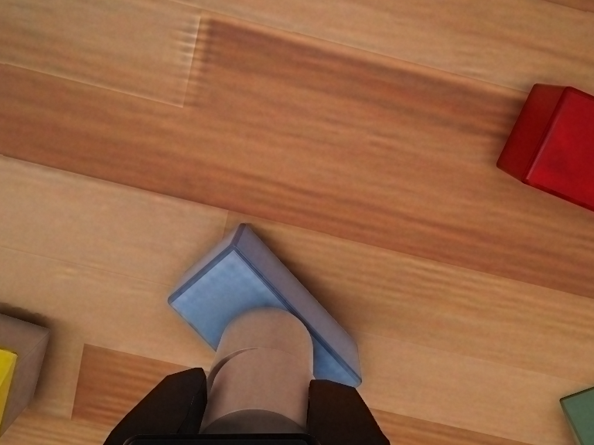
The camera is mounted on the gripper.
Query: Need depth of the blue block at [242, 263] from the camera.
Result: 190mm
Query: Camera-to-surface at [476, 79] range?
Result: 203mm
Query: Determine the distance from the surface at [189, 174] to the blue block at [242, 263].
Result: 42mm
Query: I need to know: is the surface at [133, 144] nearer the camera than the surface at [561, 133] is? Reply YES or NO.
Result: NO
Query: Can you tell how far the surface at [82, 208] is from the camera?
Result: 218mm
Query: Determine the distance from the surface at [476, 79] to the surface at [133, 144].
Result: 113mm
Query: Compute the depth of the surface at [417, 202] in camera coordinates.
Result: 214mm
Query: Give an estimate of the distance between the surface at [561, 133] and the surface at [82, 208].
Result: 153mm
